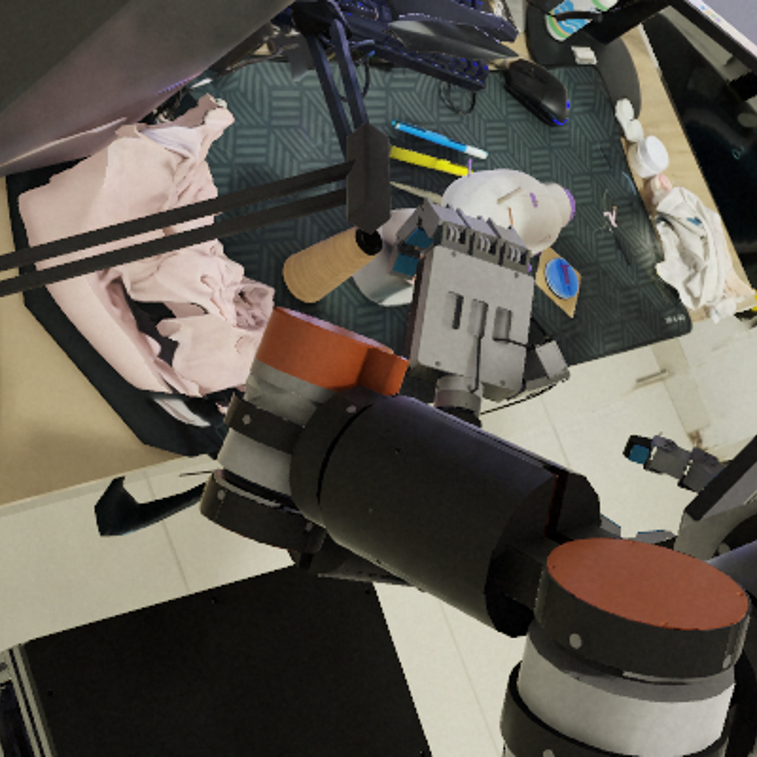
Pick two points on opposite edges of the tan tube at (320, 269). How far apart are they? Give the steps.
Real size ≈ 11.1 cm
Opposite edges: (287, 286), (382, 239)
Apparent size = √((382 - 287)² + (286 - 239)²) = 106 px
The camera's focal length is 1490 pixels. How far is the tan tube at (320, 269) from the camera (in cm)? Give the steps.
Distance = focal length × real size / apparent size = 1490 × 11.1 / 106 = 156.0 cm
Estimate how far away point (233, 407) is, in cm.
100.1
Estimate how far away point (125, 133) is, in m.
1.303
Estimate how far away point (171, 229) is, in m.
1.355
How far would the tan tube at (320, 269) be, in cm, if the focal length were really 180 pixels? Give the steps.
Distance = focal length × real size / apparent size = 180 × 11.1 / 106 = 18.8 cm
